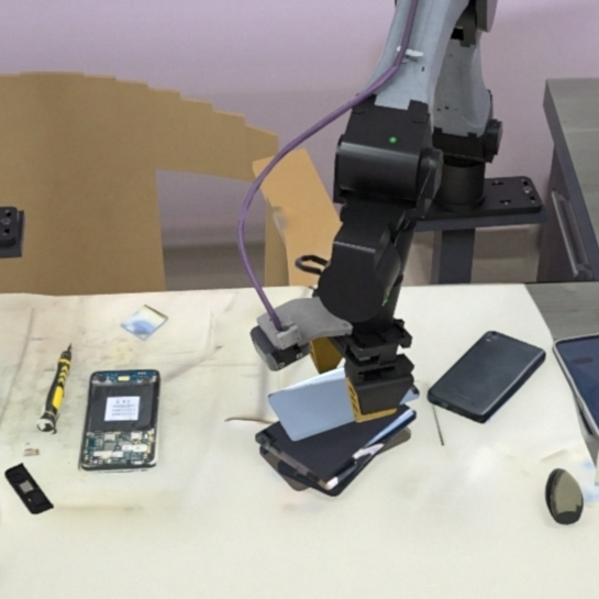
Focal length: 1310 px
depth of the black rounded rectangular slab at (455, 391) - 1.31 m
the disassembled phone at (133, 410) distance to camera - 1.30 m
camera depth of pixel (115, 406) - 1.31 m
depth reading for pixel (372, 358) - 1.16 m
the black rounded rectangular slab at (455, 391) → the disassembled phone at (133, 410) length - 0.32 m
